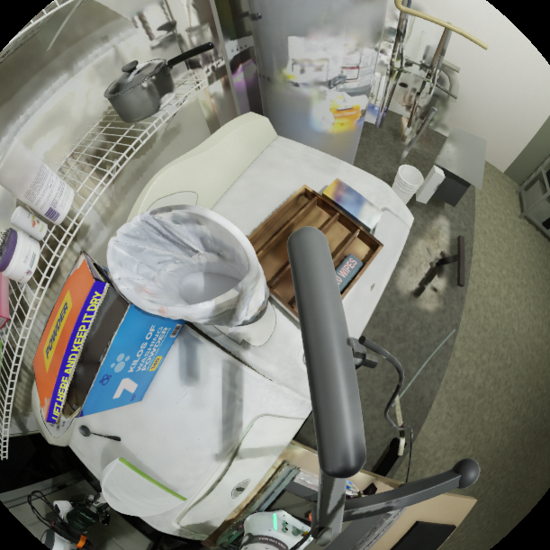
Depth check: which is nearer the camera, the white jar near (24,251) or the gray pot near (130,107)? Answer: the white jar
If you measured from the camera, would the large white bottle near (25,175) or the clear dust pan near (134,490) be closer? Answer: the large white bottle
Which object has the greater depth, the surface at (148,344) or the surface at (339,500)? Answer: the surface at (148,344)
Depth reading at the surface at (279,222)? Answer: roughly 64.9 centimetres
Find the distance between the surface at (367,54) and the camera. Answer: roughly 62.9 centimetres
What depth would a depth sensor at the camera report for the surface at (4,311)? Answer: roughly 29.6 centimetres
